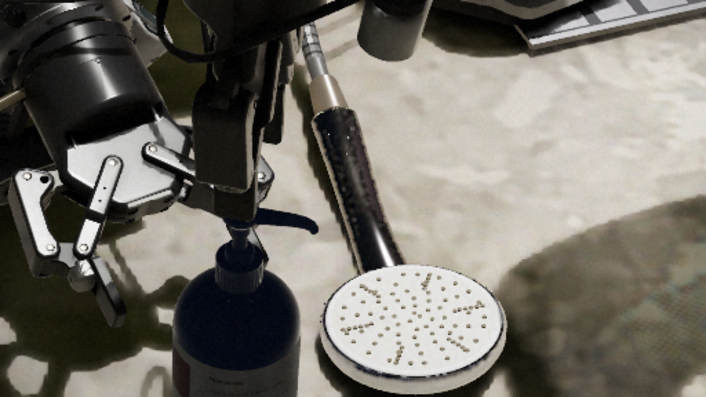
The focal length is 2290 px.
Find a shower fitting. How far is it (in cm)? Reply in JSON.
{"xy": [324, 98], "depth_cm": 155.5}
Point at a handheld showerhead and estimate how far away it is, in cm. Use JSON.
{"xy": [411, 321], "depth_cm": 142.1}
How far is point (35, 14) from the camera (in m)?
1.35
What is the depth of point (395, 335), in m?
1.41
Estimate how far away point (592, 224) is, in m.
1.54
